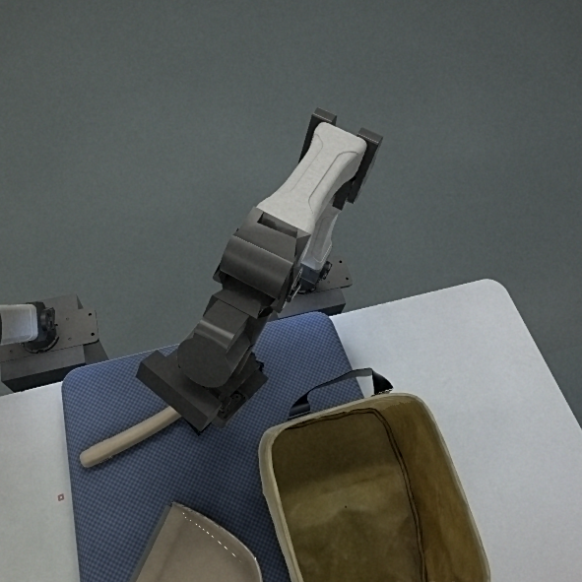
From the beige brush at 170,415 to the beige fabric basket at 387,484 it is 34 cm.
Between point 382,271 and point 549,184, the distance is 84 cm.
The distance from the camera to the beige brush at 170,415 is 79 cm.
From the viewpoint of this photo, point 469,559 is 69 cm away.
The vector from point 469,559 to point 51,185 has a length of 174 cm.
The image puts the beige fabric basket at 387,484 at a depth of 82 cm.
Along the camera's viewing axis, point 285,238 is 53 cm out.
The distance separating point 139,78 and point 285,238 is roughly 191 cm.
